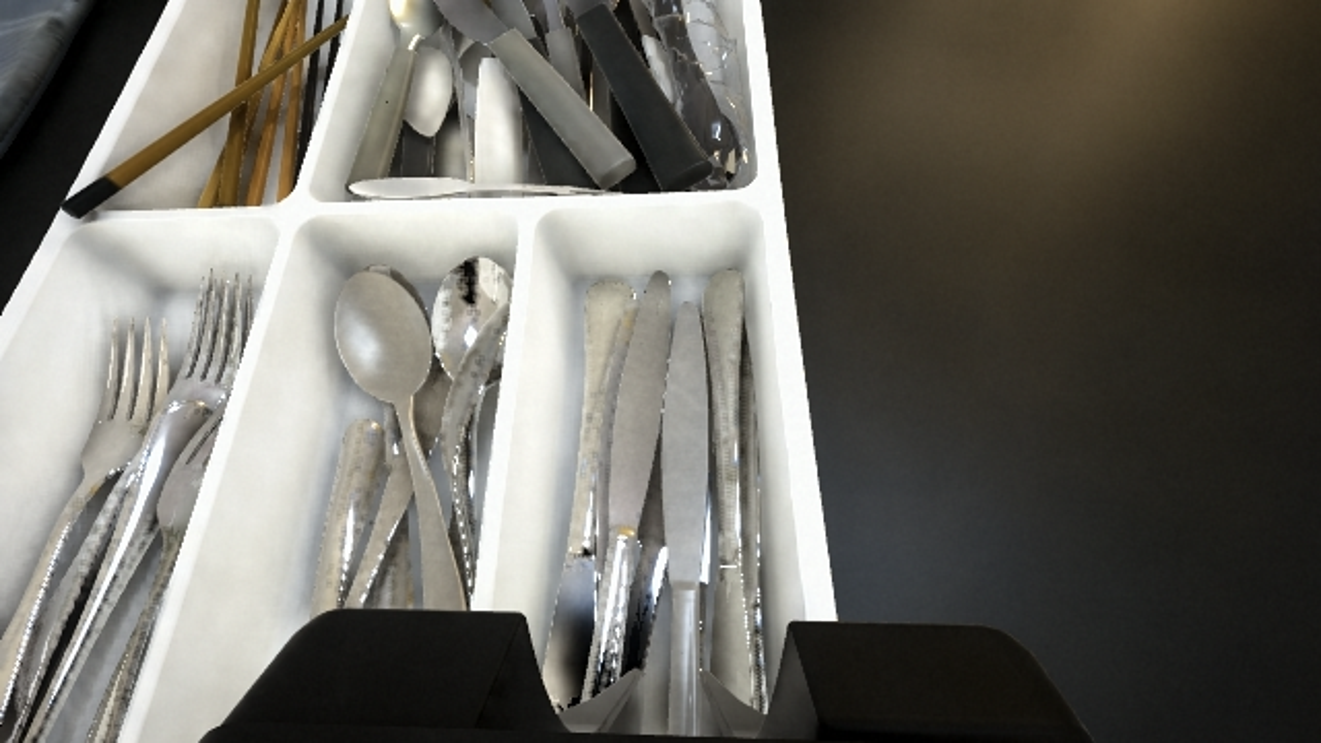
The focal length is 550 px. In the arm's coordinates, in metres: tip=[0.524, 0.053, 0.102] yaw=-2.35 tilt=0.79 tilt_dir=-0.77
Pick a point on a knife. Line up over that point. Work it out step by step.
Knife: pixel (634, 465)
Where the gripper would land: (672, 672)
Error right in the picture: about -0.015 m
Error up in the picture: about 0.067 m
Picture right, in the arm's axes = (cos(yaw), sin(yaw)) = (cos(-2.35), sin(-2.35)) = (-0.703, -0.711)
Picture up, in the arm's axes = (-sin(yaw), cos(yaw)) = (0.711, -0.703)
Move = error right * picture right + error up * picture up = -0.015 * (-0.703, -0.711) + 0.067 * (0.711, -0.703) = (0.058, -0.036) m
Target = tip + move = (0.524, 0.053) + (0.058, -0.036) = (0.582, 0.017) m
Distance to move = sqrt(0.058^2 + (-0.036)^2) = 0.068 m
Already lined up (within 0.02 m)? 0.068 >= 0.02, so no
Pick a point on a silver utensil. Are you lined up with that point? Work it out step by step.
Silver utensil: pixel (387, 514)
Where the gripper would land: (672, 672)
Error right in the picture: about -0.104 m
Error up in the picture: about 0.047 m
Picture right, in the arm's axes = (cos(yaw), sin(yaw)) = (cos(-2.35), sin(-2.35)) = (-0.703, -0.711)
Picture up, in the arm's axes = (-sin(yaw), cos(yaw)) = (0.711, -0.703)
Move = error right * picture right + error up * picture up = -0.104 * (-0.703, -0.711) + 0.047 * (0.711, -0.703) = (0.107, 0.041) m
Target = tip + move = (0.524, 0.053) + (0.107, 0.041) = (0.631, 0.094) m
Distance to move = sqrt(0.107^2 + 0.041^2) = 0.115 m
Lined up (within 0.02 m)? 0.115 >= 0.02, so no
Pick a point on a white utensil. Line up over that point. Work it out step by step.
White utensil: pixel (434, 102)
Where the gripper would land: (672, 672)
Error right in the picture: about -0.122 m
Error up in the picture: about 0.244 m
Picture right, in the arm's axes = (cos(yaw), sin(yaw)) = (cos(-2.35), sin(-2.35)) = (-0.703, -0.711)
Picture up, in the arm's axes = (-sin(yaw), cos(yaw)) = (0.711, -0.703)
Move = error right * picture right + error up * picture up = -0.122 * (-0.703, -0.711) + 0.244 * (0.711, -0.703) = (0.259, -0.085) m
Target = tip + move = (0.524, 0.053) + (0.259, -0.085) = (0.783, -0.032) m
Distance to move = sqrt(0.259^2 + (-0.085)^2) = 0.273 m
Already lined up (within 0.02 m)? 0.273 >= 0.02, so no
